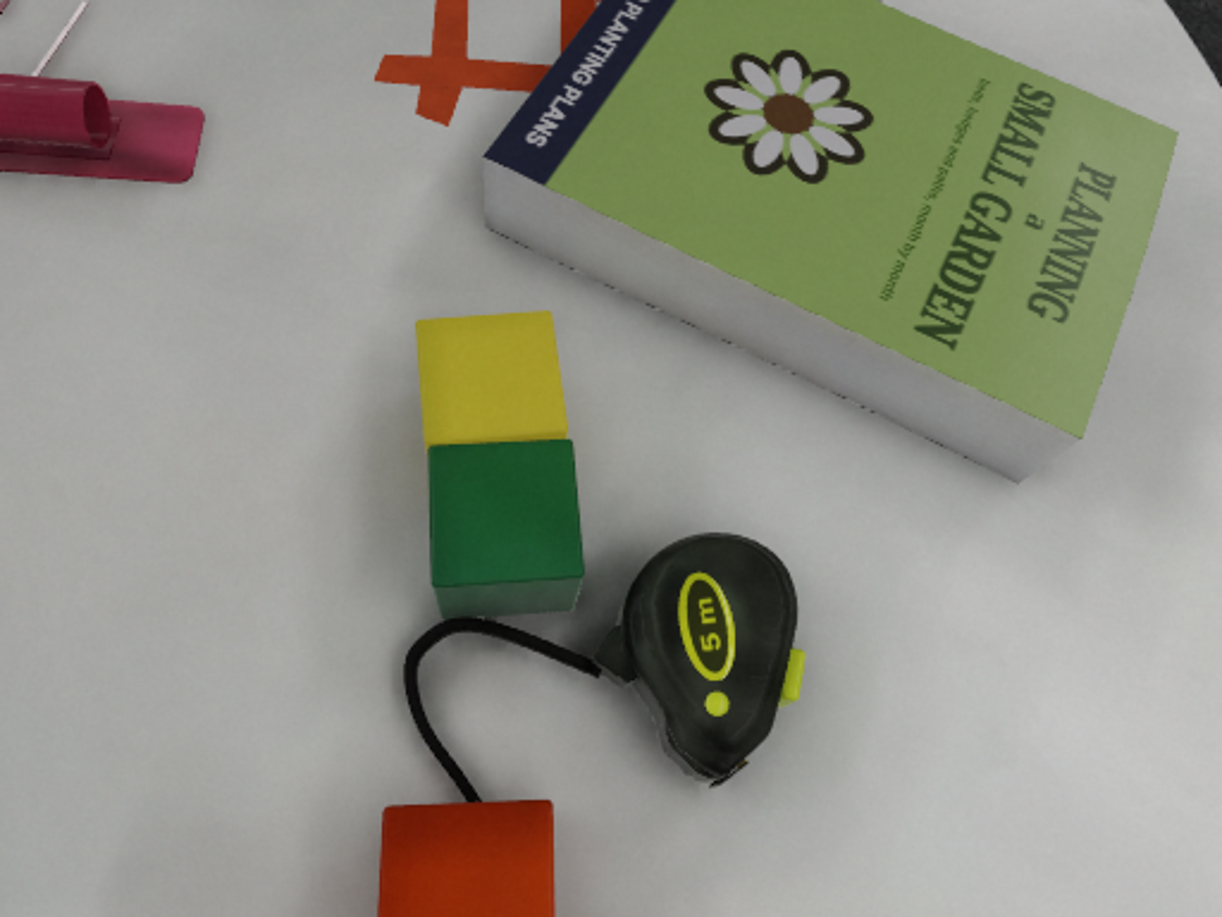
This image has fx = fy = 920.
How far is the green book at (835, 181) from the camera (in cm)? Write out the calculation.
True size ≈ 25.4 cm
Edge pixels: (563, 51), (1122, 319)
Size in pixels = √((1122 − 563)² + (319 − 51)²) = 620 px
Depth = focal length × true size ÷ size in pixels = 920 × 25.4 ÷ 620 = 37.7 cm
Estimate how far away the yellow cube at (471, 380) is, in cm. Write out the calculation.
True size ≈ 4.9 cm
Edge pixels: (420, 385), (560, 373)
Size in pixels = √((560 − 420)² + (385 − 373)²) = 141 px
Depth = focal length × true size ÷ size in pixels = 920 × 4.9 ÷ 141 = 32.0 cm
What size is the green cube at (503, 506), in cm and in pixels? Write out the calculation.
True size ≈ 6.5 cm
Edge pixels: (500, 441), (509, 616)
Size in pixels = √((509 − 500)² + (616 − 441)²) = 175 px
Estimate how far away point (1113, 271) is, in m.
0.376
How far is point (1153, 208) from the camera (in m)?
0.392
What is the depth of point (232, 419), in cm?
36.4
